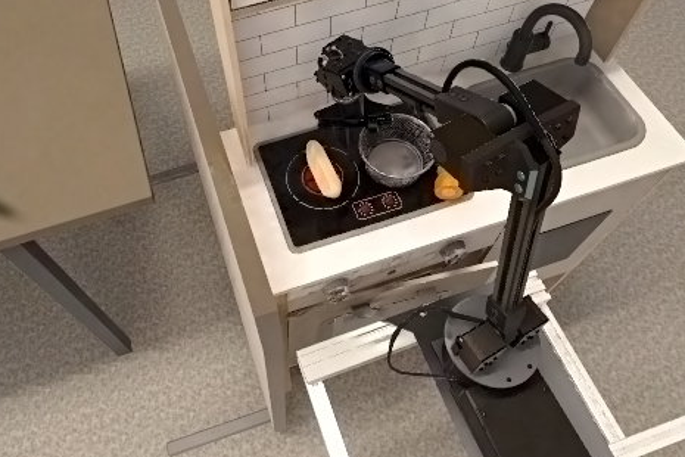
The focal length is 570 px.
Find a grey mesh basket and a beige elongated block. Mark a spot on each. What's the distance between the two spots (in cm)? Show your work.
Grey mesh basket: pixel (389, 158), depth ≈ 84.6 cm
Beige elongated block: pixel (320, 170), depth ≈ 81.0 cm
Offset in the image plane ≈ 10.7 cm
Depth offset = 84.6 − 81.0 = 3.6 cm
Distance = √(offset in the image plane² + depth offset²) = √(10.7² + 3.6²) = 11.3 cm
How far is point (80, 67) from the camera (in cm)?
98.6
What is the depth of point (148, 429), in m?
1.305
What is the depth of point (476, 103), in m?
0.457
